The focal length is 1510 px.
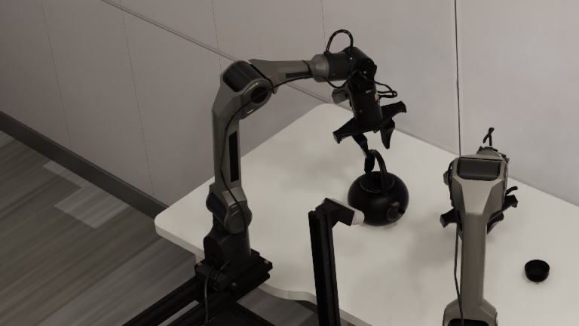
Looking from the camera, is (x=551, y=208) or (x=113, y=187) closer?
(x=551, y=208)

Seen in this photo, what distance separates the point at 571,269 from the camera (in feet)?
10.25

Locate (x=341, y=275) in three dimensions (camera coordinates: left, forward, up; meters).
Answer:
(-0.108, 3.173, -0.237)

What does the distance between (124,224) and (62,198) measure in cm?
26.6

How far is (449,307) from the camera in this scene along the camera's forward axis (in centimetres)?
271.1

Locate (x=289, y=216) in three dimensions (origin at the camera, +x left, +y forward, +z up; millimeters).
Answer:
(-1, 3355, -120)

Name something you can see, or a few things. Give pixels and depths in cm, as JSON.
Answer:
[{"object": "black round container", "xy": [531, 271], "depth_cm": 312.1}, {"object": "black teapot", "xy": [381, 203], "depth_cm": 324.7}]

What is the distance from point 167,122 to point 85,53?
1.197 feet

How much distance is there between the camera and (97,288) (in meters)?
4.39

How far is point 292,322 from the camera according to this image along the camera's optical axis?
165.33 inches

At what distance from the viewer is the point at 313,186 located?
3.44m

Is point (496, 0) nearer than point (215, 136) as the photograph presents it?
No

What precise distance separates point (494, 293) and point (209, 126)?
132.1cm

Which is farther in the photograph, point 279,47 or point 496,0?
point 279,47

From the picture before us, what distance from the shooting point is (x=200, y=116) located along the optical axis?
419.4 cm

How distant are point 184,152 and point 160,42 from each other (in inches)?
14.05

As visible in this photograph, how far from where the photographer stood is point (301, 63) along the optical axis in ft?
9.81

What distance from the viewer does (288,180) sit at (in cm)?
346.7
